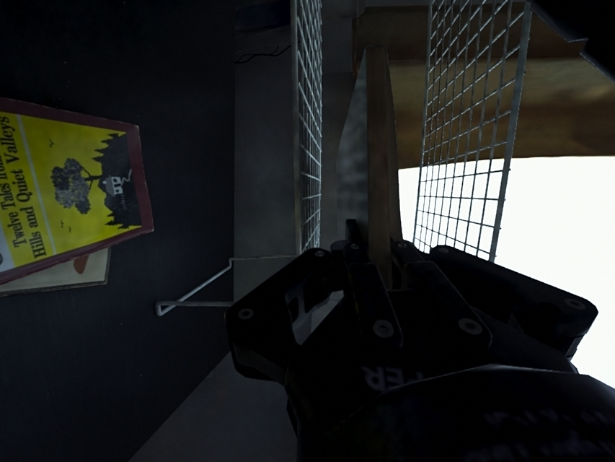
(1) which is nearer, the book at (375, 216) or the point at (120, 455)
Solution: The book at (375, 216) sits closer.
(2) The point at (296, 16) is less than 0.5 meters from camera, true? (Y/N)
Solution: Y
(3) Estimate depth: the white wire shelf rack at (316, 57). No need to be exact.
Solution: Roughly 0.38 meters from the viewpoint.
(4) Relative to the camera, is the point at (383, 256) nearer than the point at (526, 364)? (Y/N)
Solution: N
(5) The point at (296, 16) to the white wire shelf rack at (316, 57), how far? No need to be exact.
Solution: I get 0.17 meters.
